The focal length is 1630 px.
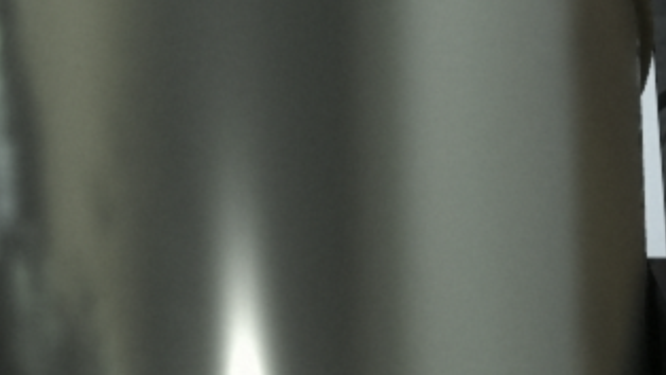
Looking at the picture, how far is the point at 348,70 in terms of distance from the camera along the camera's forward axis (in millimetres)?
130

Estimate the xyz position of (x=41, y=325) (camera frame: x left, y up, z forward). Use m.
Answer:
(0.023, -0.011, 0.128)

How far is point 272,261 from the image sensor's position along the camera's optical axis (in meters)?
0.121

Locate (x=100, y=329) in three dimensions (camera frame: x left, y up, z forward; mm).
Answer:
(18, -11, 123)

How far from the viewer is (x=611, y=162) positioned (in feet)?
0.466

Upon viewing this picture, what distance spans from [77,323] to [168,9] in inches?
1.09

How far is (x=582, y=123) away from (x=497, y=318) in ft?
0.078

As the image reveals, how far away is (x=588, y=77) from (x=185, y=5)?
0.036 m

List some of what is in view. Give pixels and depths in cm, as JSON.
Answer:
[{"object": "steel cup", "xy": [406, 297], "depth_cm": 12.1}]

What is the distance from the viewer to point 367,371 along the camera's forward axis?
4.62 inches

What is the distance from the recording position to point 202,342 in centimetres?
11.9

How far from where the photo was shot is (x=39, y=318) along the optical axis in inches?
5.04

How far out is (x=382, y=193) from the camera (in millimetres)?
125

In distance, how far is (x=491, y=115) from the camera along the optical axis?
132 mm
